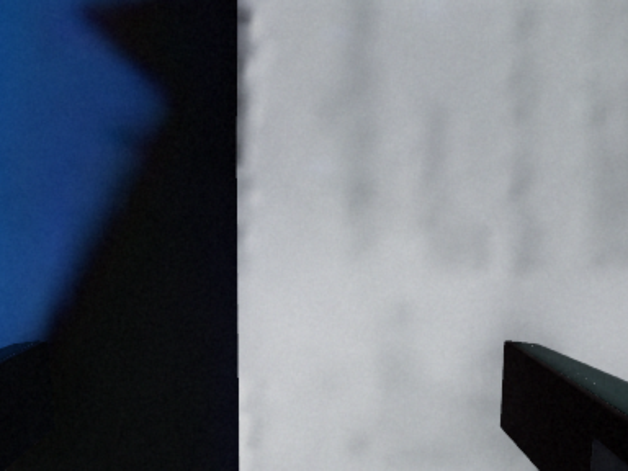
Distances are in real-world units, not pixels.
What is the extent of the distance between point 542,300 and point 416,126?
0.05 metres

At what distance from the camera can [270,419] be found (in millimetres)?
84

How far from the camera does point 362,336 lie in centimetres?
8.3

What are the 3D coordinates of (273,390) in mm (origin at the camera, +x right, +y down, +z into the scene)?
(-10, 38, 84)

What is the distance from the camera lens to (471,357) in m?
0.09

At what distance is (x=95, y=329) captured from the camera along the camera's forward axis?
84mm

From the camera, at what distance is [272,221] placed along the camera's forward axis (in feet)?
0.26

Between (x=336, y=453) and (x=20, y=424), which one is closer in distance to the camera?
(x=20, y=424)

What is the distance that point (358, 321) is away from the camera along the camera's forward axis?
3.27 inches

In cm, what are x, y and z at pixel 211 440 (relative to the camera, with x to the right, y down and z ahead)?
(-2.7, 5.3, 8.8)

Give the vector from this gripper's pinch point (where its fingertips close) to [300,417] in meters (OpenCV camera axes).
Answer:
(0.005, 0.015, -0.007)

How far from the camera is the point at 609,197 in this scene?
82 mm

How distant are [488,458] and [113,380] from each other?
97 mm

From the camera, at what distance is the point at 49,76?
7.7cm

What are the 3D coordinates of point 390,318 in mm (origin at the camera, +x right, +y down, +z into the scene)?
(18, 20, 83)

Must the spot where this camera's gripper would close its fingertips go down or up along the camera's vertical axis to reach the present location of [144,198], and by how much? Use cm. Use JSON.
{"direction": "up", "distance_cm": 3.9}

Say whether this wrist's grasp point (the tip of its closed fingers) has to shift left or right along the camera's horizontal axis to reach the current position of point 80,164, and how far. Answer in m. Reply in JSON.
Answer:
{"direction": "left", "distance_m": 0.047}

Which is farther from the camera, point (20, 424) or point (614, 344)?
point (614, 344)

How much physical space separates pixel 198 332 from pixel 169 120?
0.172 feet

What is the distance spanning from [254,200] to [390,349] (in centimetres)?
4.9

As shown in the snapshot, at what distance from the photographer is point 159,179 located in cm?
8.2

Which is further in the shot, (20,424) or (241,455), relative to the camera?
(241,455)

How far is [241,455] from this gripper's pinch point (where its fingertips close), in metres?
0.03

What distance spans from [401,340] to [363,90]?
6.0 cm

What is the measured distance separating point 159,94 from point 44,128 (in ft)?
0.09
